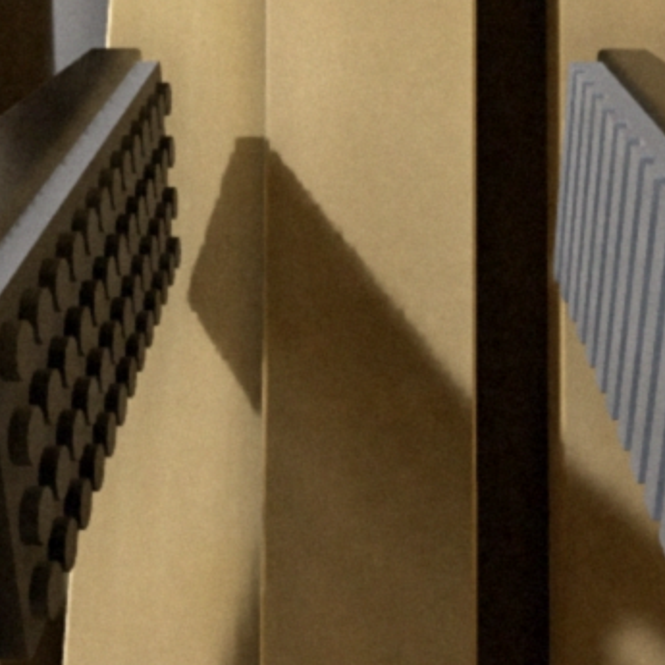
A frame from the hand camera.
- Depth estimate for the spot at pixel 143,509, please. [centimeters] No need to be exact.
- 12 cm.
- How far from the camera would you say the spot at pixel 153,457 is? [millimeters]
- 125 mm.
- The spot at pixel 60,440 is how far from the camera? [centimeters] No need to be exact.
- 7 cm.
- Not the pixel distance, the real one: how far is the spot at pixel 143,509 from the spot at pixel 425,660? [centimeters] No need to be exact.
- 3 cm.
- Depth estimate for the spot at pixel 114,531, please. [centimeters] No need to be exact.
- 13 cm.
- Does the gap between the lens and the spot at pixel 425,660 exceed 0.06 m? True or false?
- True.
